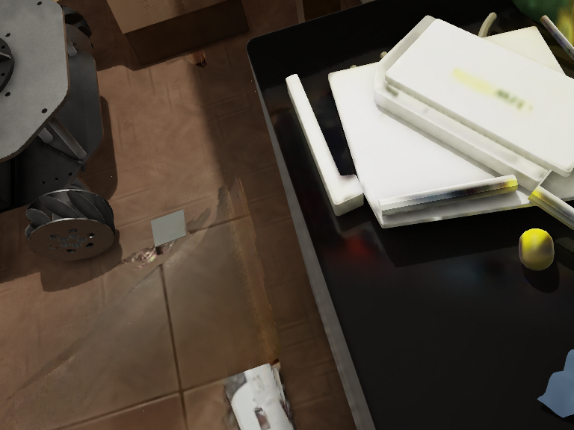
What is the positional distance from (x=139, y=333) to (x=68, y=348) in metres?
0.160

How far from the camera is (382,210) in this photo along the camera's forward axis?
0.360m

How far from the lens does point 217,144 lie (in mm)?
1328

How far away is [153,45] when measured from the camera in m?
1.455

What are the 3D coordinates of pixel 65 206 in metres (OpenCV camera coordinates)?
(-0.461, -0.018, 1.069)

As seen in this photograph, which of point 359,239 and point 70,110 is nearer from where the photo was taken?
point 359,239

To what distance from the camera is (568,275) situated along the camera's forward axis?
357 millimetres

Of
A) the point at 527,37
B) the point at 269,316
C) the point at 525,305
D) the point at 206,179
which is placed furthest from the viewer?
the point at 206,179

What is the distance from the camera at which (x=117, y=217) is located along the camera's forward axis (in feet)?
4.141

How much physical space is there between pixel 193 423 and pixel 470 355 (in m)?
0.798

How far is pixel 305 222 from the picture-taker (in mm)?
409

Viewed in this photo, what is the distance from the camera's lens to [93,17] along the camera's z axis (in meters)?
1.639

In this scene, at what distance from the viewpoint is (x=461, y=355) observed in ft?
1.120

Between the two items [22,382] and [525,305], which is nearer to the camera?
[525,305]

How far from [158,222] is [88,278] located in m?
0.204

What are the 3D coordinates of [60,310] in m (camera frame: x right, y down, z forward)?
(-0.513, 0.217, 1.163)

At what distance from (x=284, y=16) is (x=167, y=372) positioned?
1.052 metres
